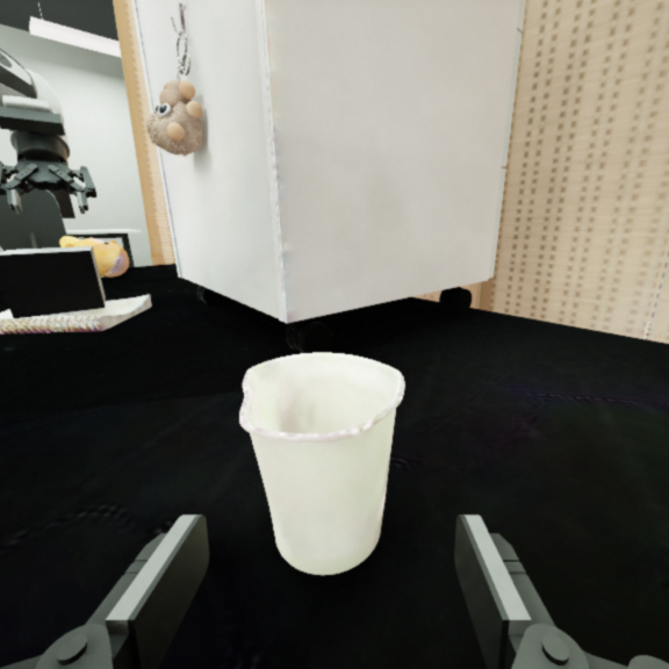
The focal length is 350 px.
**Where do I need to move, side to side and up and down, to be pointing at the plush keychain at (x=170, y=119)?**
Go 7.6 in left and 9.7 in up.

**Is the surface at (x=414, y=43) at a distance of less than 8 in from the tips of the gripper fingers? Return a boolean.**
false

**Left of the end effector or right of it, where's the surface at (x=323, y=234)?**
Left, that's it.

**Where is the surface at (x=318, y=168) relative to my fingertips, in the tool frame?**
Move 1.1 in left, 7.1 in up and 9.3 in forward.

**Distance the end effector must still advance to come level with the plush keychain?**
Around 11.8 in forward.

